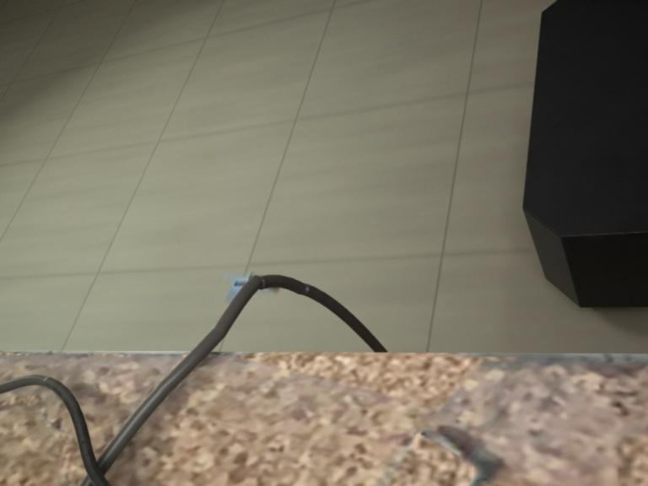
depth to the point at x=205, y=385: 31.5 cm
depth to the point at x=459, y=436: 25.4 cm
depth to the black charger cable at x=98, y=478: 27.6 cm
depth to the point at x=110, y=470: 30.9 cm
depth to the point at x=503, y=454: 24.4 cm
depth to the point at x=261, y=485: 27.5 cm
nearer of the point at x=571, y=193 and the point at x=13, y=445: The point at x=13, y=445
the black charger cable at x=98, y=478 ↔ the point at x=503, y=454 distance: 15.4 cm
